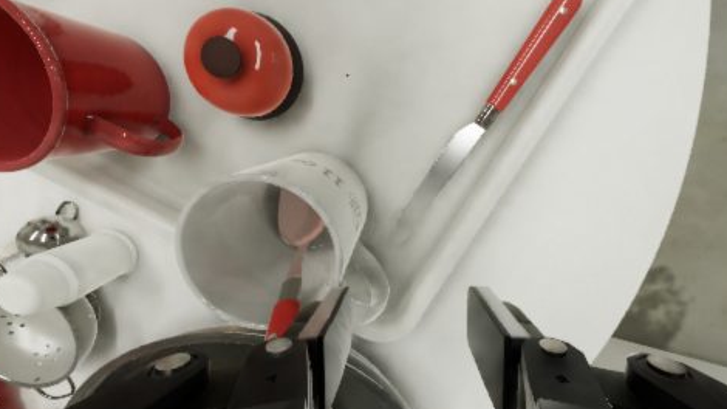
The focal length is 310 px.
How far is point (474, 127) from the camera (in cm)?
21.8
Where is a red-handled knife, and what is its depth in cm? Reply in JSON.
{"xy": [407, 220], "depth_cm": 23.9}
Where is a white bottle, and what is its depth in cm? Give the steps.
Location: (68, 268)
Endpoints: (71, 241), (95, 289)
Span in pixels = √((95 - 71)² + (289 - 241)²) = 54 px
True span ≈ 3.9 cm
Depth = focal length × true span / span in pixels = 310 × 3.9 / 54 = 22.4 cm
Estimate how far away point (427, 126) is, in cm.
22.4
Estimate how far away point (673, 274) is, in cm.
103.5
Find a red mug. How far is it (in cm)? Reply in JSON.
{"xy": [50, 70], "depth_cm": 14.3}
